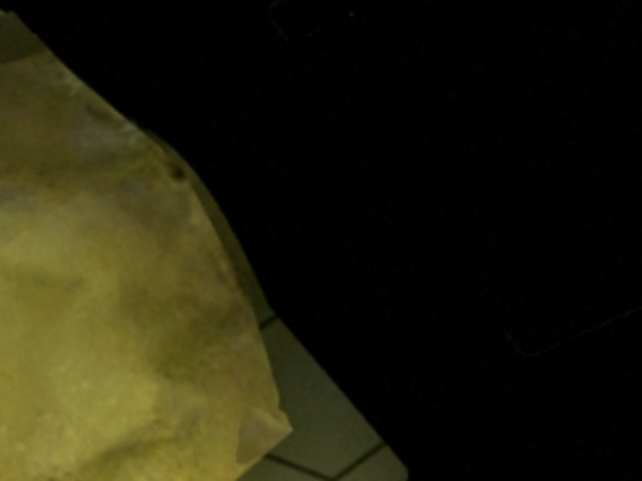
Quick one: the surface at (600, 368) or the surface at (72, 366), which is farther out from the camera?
surface at (600, 368)

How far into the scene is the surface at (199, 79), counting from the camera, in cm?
98.7

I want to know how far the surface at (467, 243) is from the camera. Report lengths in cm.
97.4

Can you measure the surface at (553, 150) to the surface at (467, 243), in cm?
2.7

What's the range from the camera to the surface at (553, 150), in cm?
98.3

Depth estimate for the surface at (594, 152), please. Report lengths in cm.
98.3

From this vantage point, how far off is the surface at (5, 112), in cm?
83.5

